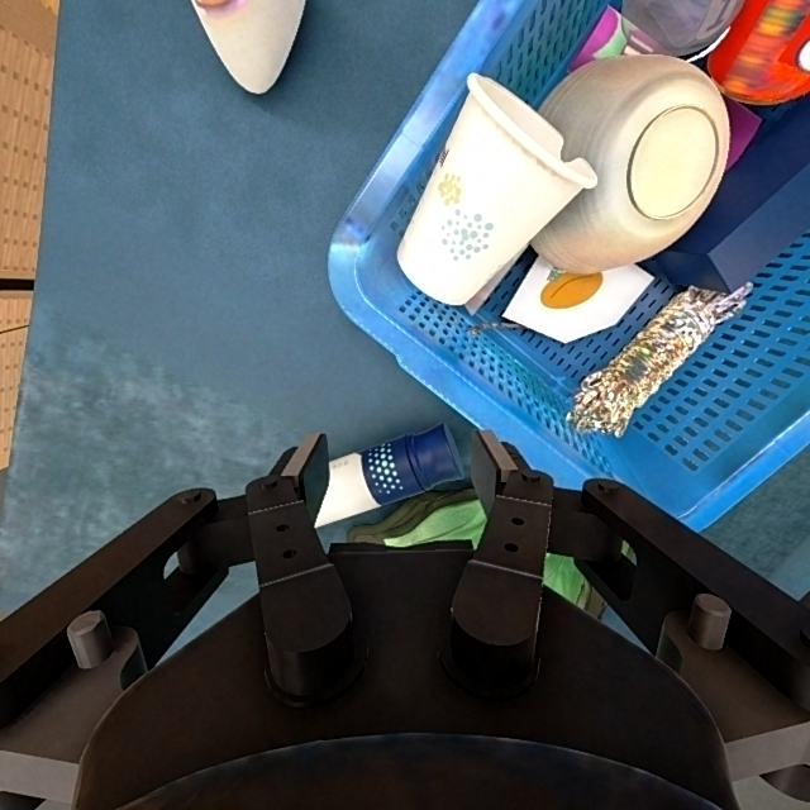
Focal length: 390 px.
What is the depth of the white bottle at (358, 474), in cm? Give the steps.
Real span ≈ 4.6 cm
Endpoints: (352, 454), (370, 508)
Span in pixels = √((370 − 352)² + (508 − 454)²) = 57 px
Depth = focal length × real span / span in pixels = 390 × 4.6 / 57 = 31.5 cm
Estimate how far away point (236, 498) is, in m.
0.111
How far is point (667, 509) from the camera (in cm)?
23.2
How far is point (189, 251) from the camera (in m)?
0.317
